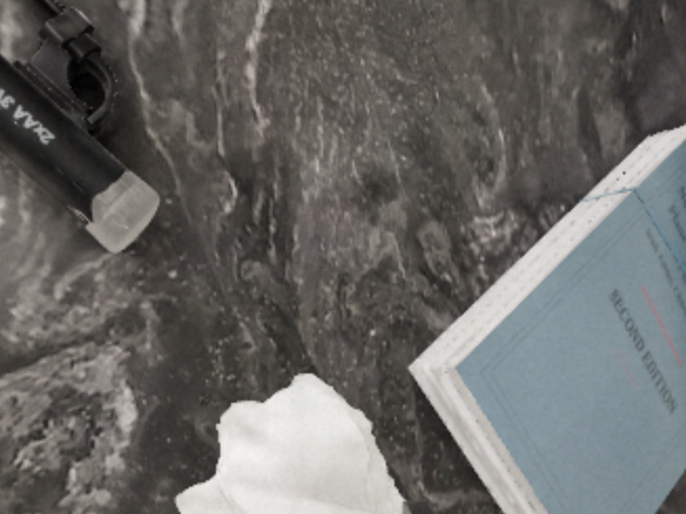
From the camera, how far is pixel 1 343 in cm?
17.0

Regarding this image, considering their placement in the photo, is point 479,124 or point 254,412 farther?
point 479,124

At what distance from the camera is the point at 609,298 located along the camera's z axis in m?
0.288

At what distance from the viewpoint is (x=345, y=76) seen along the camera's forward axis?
0.246 metres

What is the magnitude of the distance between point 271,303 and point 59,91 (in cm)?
12.3

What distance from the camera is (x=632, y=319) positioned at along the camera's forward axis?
0.296 meters

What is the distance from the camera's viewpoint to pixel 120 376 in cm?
19.1

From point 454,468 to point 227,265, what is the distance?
16.4cm

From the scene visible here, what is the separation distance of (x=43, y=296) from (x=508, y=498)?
0.252 m

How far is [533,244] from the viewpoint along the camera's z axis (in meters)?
0.302

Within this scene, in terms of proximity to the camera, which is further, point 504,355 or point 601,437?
point 601,437

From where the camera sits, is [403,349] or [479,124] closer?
[403,349]

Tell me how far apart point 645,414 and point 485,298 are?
112mm

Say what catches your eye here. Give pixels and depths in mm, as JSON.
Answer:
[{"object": "blue book", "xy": [567, 349], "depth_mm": 272}]

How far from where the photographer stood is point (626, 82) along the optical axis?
34.5 cm

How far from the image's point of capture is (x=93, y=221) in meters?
0.161

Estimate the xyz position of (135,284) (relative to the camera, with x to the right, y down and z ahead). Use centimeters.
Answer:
(-8.8, 1.2, 19.5)

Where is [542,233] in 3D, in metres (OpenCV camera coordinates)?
(0.113, -0.014, 0.306)
